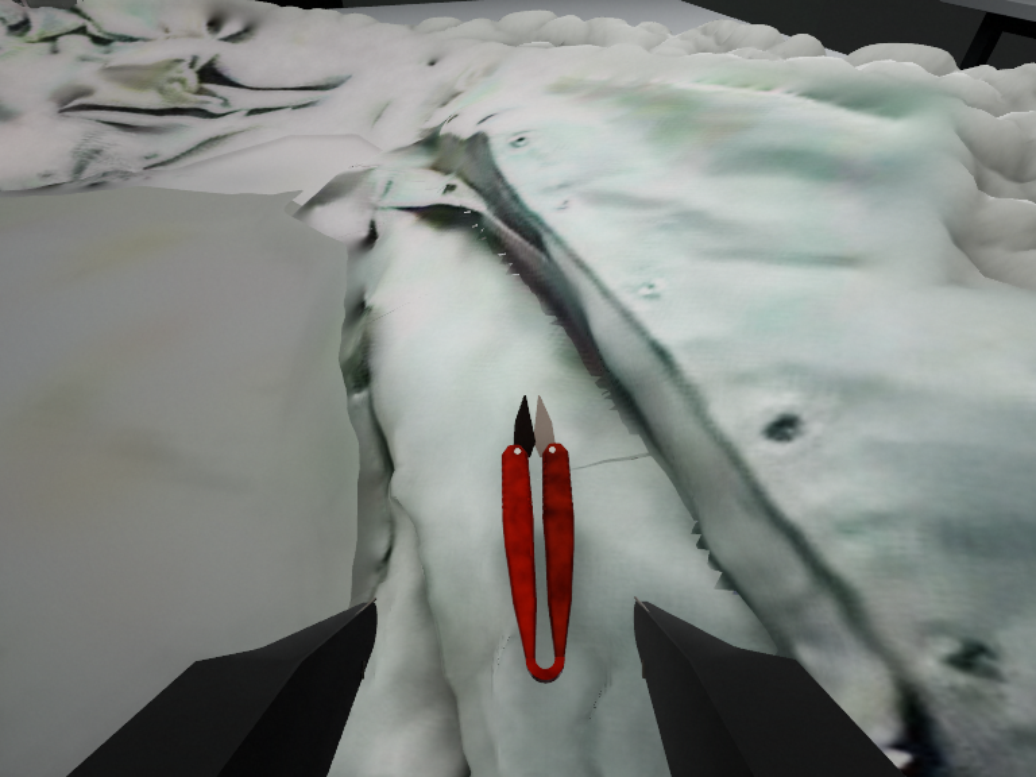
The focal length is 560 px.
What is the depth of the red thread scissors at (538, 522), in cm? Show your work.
Physical size ≈ 10.7 cm
Edges: (538, 399), (538, 681)
Size in the image = 681 - 399 = 282 px
Distance = focal length · physical size / size in the image = 560 · 10.7 / 282 = 21.2 cm
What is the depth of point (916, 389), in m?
0.225
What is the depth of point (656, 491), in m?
0.235
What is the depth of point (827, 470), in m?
0.193
